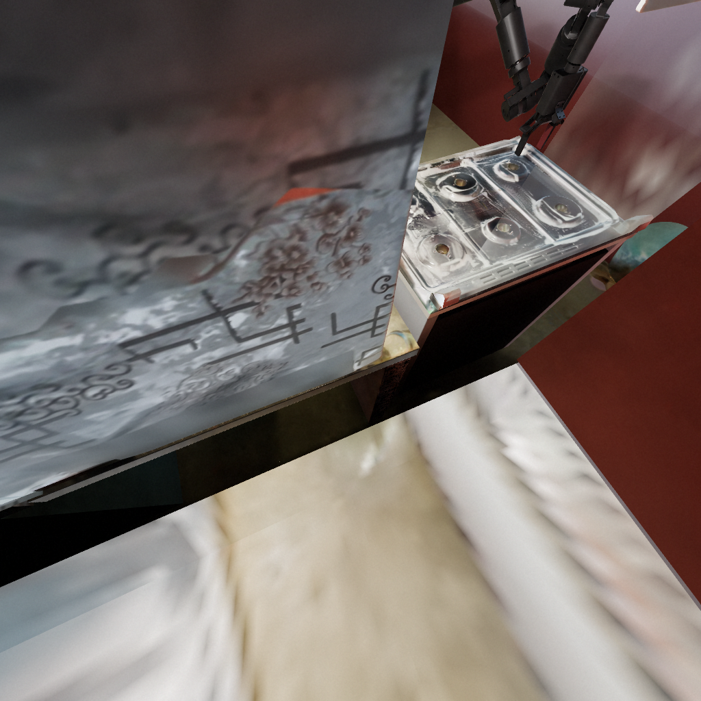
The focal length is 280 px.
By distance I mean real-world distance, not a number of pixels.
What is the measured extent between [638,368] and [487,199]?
0.912 m

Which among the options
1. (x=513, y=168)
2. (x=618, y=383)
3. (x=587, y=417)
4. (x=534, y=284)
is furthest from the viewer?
(x=587, y=417)

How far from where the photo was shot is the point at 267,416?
5.113 feet

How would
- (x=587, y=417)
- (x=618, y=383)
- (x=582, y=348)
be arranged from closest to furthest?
(x=618, y=383)
(x=582, y=348)
(x=587, y=417)

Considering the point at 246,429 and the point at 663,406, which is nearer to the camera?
the point at 663,406

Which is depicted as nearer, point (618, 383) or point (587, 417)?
point (618, 383)

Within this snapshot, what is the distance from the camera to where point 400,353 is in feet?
2.593

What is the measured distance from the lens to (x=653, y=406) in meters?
1.112

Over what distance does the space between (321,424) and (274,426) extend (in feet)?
0.852

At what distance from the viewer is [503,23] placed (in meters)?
0.893

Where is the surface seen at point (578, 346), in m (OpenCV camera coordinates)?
(1.078, -0.018, 1.317)

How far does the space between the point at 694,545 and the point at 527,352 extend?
1.002 metres

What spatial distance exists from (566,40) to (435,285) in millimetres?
768

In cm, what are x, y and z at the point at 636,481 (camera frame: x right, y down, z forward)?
(131.8, 60.5, 128.6)

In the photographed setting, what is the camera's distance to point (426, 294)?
77.9 cm

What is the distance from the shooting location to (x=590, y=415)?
138.7cm

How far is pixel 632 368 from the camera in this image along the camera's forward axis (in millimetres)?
1134

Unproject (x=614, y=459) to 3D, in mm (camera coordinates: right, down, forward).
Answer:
(1276, 525, 1348)

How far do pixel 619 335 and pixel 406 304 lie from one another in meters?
0.958

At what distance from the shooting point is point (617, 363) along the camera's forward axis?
118.1 centimetres

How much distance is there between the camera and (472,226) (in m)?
0.923

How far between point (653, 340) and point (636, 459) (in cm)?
58.9
